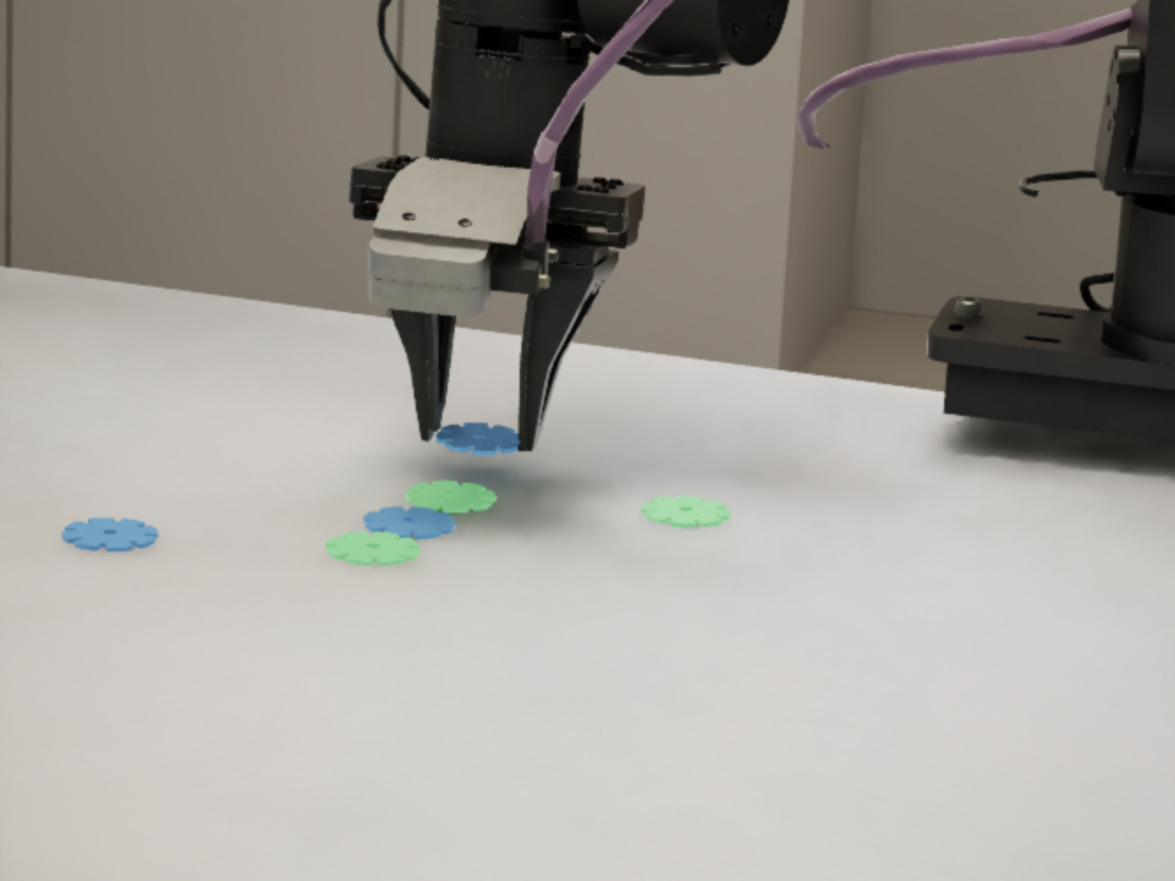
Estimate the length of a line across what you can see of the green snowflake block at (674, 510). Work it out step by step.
Physical size ~ 3.3 cm
Endpoints: (641, 510), (731, 510)
Size in pixels = 731 - 641 = 90 px
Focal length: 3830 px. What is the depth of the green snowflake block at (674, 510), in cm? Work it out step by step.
Distance from the camera = focal length * physical size / size in pixels = 3830 * 3.3 / 90 = 140.4 cm
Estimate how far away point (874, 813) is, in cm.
115.6
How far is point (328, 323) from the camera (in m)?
1.634
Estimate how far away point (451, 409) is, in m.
1.526
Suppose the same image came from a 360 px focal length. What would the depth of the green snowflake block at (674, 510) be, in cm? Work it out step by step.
Distance from the camera = focal length * physical size / size in pixels = 360 * 3.3 / 90 = 13.2 cm
